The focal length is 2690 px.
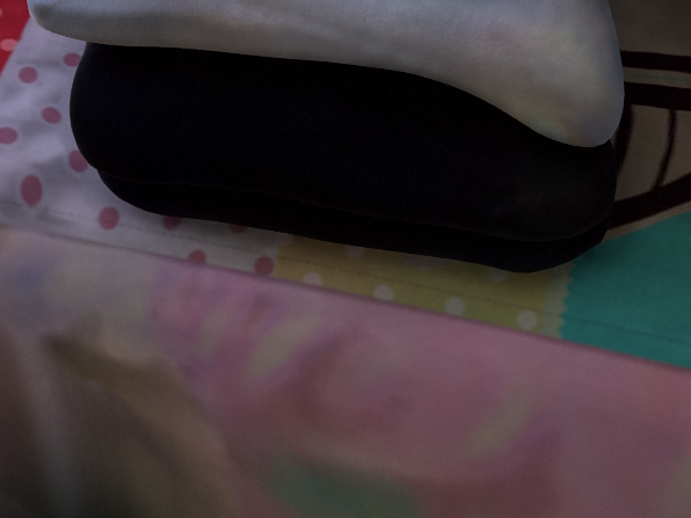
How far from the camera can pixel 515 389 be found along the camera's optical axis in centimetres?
90.6

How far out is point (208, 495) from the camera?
1.005 m

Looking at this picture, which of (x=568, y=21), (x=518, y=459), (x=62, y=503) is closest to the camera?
(x=568, y=21)

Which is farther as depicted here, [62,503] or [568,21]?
[62,503]

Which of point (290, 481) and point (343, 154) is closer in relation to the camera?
point (343, 154)

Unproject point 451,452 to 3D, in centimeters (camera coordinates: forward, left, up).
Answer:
(94.3, -3.7, -6.8)

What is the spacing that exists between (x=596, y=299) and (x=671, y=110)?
0.275 ft

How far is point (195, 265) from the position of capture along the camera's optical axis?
0.918 metres

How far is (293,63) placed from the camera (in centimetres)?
87.0

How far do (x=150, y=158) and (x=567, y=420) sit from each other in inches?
6.60

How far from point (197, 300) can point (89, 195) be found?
52 millimetres

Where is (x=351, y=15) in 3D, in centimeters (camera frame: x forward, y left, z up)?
(81.2, -0.2, 7.4)

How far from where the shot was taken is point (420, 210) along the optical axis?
2.775 ft

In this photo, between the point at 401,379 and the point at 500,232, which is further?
the point at 401,379

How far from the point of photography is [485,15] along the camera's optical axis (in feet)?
2.621

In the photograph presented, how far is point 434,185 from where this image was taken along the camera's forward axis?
2.757ft

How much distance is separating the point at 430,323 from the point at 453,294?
1.3cm

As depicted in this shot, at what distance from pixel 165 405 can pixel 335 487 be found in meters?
0.070

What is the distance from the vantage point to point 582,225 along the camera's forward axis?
0.845 metres

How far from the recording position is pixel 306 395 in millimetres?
941

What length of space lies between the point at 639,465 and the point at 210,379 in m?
0.154

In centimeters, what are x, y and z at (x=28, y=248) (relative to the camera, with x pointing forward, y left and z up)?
(92.7, 10.9, 0.4)

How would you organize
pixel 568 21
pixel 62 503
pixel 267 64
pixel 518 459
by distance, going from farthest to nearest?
pixel 62 503
pixel 518 459
pixel 267 64
pixel 568 21
